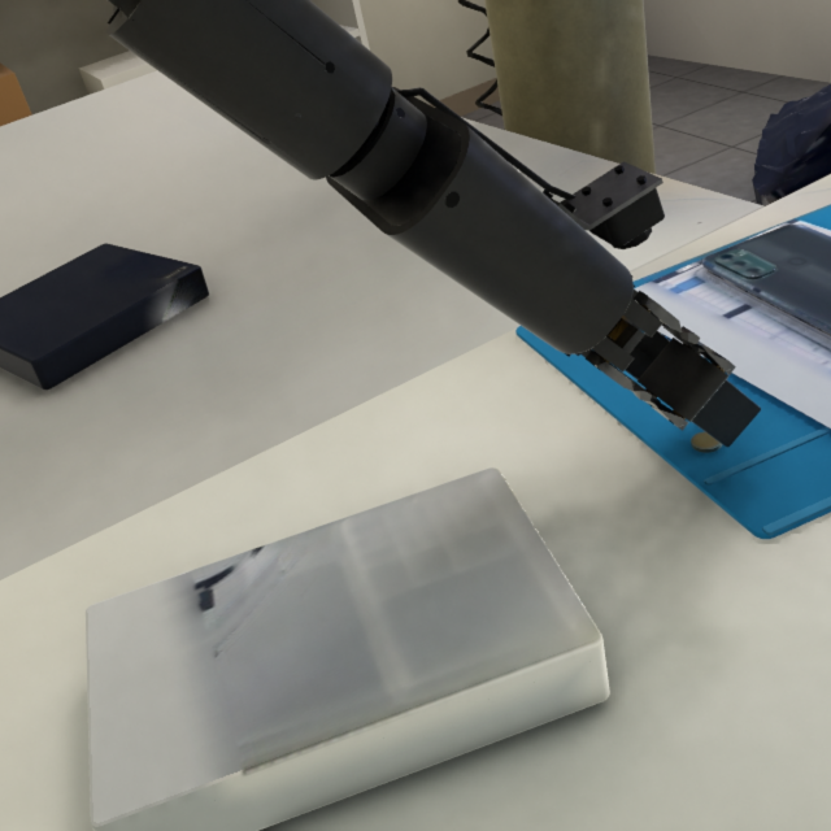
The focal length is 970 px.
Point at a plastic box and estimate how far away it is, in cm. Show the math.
Location: (421, 627)
Edge pixels: (88, 747), (568, 581)
Span in pixels = sqrt((568 - 88)**2 + (747 - 581)**2) = 508 px
Real span ~ 19.3 cm
Depth = focal length * real span / span in pixels = 970 * 19.3 / 508 = 36.9 cm
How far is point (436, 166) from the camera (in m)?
0.319
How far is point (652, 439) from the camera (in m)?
0.484
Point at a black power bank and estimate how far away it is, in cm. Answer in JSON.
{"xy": [60, 308], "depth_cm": 74.4}
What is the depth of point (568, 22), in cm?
93.6
